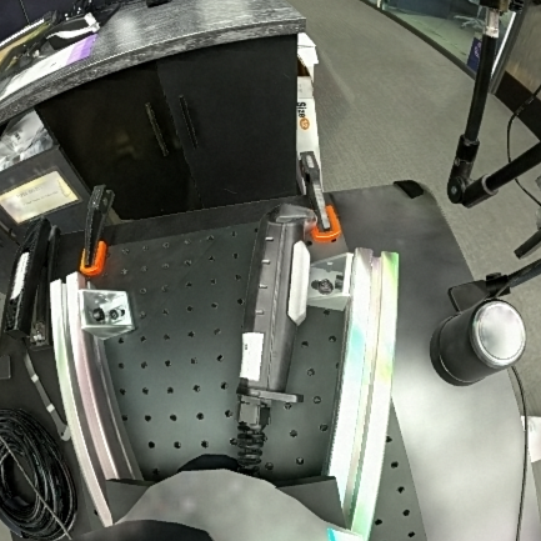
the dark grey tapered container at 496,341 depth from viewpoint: 190 mm.
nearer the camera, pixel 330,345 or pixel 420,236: Pixel 330,345.
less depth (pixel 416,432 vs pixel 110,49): Pixel 416,432.
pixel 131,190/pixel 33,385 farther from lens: Pixel 131,190.
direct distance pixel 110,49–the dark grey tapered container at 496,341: 788 mm.
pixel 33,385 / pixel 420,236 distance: 487 mm.
